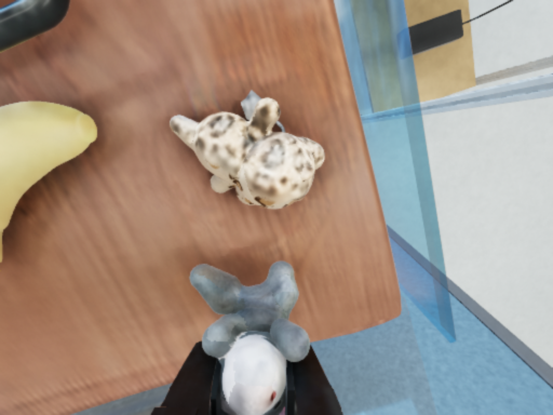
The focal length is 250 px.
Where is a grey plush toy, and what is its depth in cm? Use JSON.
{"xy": [257, 313], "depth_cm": 10.8}
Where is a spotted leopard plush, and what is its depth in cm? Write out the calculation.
Location: (248, 151)
Edge pixels: (212, 114), (300, 200)
Span in the image = √((300 − 212)² + (200 − 114)²) = 123 px
True span ≈ 5.1 cm
Distance from the camera = focal length × true span ÷ span in the image = 250 × 5.1 ÷ 123 = 10.4 cm
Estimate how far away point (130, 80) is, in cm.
11.6
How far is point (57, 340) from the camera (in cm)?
15.1
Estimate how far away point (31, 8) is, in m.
0.07
